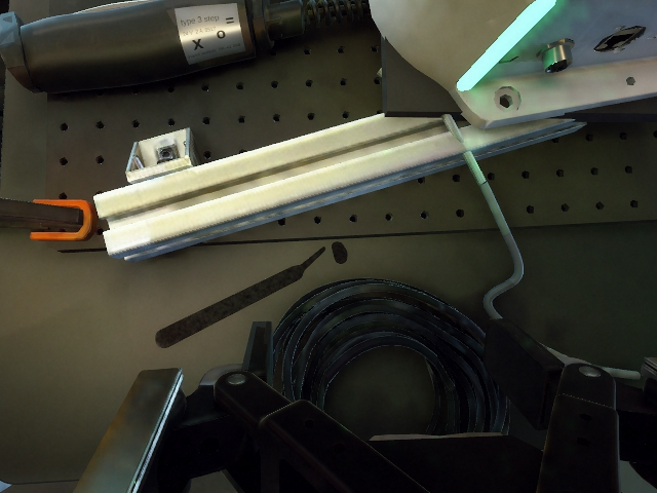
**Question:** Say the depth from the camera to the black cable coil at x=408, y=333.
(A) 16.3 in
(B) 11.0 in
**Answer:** (B)

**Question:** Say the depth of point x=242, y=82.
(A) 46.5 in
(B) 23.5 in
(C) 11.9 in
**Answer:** (C)

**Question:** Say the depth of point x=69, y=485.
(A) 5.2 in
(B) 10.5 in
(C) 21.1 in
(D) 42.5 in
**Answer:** (D)

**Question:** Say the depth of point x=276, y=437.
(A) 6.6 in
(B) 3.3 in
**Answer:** (B)

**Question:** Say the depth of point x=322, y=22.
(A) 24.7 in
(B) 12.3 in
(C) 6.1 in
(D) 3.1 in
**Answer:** (B)

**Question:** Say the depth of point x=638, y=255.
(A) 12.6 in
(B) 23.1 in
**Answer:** (A)

